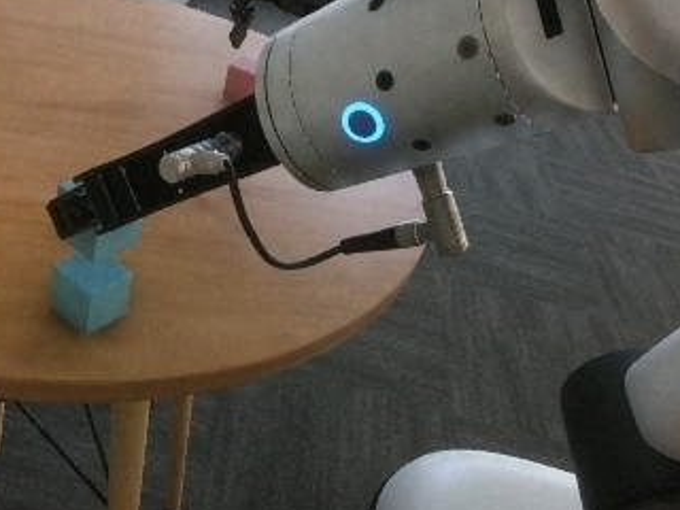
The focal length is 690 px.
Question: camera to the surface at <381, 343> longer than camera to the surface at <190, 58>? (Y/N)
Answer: Y

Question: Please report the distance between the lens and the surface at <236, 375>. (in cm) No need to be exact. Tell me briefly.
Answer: 37 cm, roughly.

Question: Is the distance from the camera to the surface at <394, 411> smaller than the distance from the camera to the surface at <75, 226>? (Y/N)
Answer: N

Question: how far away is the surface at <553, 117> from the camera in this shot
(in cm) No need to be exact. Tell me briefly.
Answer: 19 cm.

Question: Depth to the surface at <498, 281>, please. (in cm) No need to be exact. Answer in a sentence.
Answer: The depth is 200 cm.

